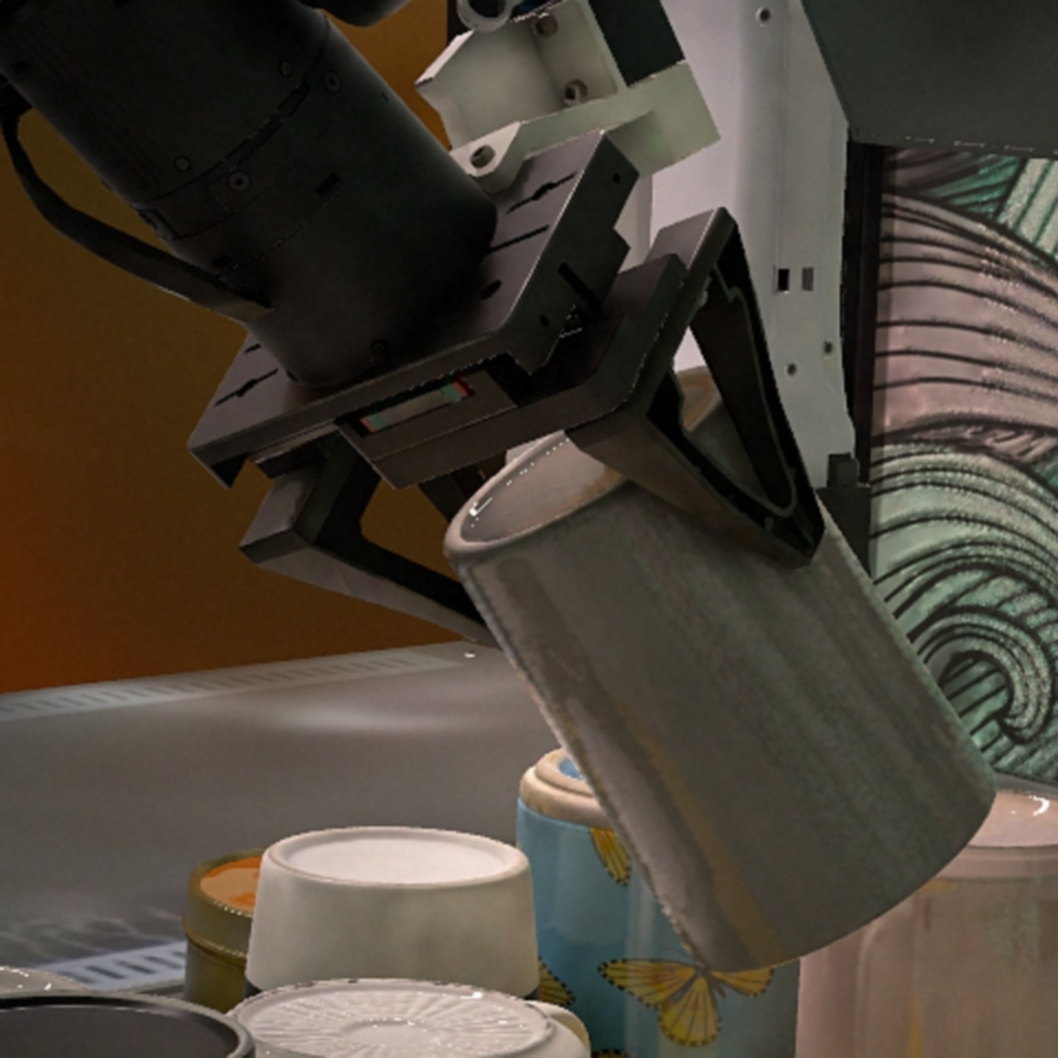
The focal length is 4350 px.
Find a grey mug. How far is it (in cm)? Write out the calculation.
Pixel: (673, 684)
Endpoints: (573, 763), (870, 581)
Size in the image = √((870 − 573)² + (763 − 581)²) = 348 px
Physical size ≈ 7.7 cm
Depth = focal length × physical size ÷ size in the image = 4350 × 7.7 ÷ 348 = 96.2 cm
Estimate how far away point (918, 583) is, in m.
1.810
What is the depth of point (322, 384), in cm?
91.7
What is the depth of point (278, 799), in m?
1.642
